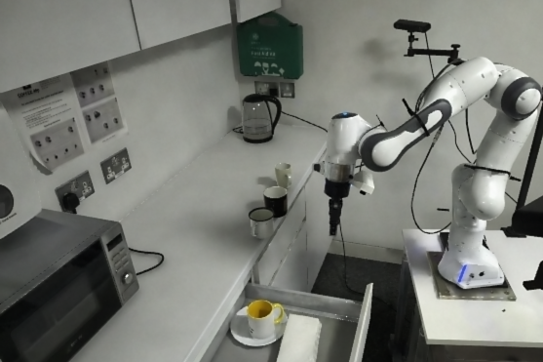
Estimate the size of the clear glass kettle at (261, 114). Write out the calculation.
Actual span: about 22.6 cm
Opposite edges: (261, 94), (261, 138)
Span in pixels = 138 - 94 = 44 px
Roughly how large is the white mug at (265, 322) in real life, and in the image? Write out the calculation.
Actual span: about 11.7 cm
Opposite edges: (265, 300), (265, 338)
Span in pixels = 338 - 300 = 38 px
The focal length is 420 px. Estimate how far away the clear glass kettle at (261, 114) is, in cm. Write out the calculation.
Depth = focal length * actual span / span in pixels = 420 * 22.6 / 44 = 215.7 cm
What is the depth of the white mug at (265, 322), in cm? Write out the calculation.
Depth = focal length * actual span / span in pixels = 420 * 11.7 / 38 = 129.3 cm
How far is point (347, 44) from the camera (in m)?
2.159
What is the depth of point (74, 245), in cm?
102.4
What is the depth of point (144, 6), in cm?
114.7
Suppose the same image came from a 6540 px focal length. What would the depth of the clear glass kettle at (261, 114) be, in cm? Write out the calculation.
Depth = focal length * actual span / span in pixels = 6540 * 22.6 / 44 = 3359.2 cm
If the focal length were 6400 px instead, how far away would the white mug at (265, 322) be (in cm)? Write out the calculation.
Depth = focal length * actual span / span in pixels = 6400 * 11.7 / 38 = 1970.5 cm
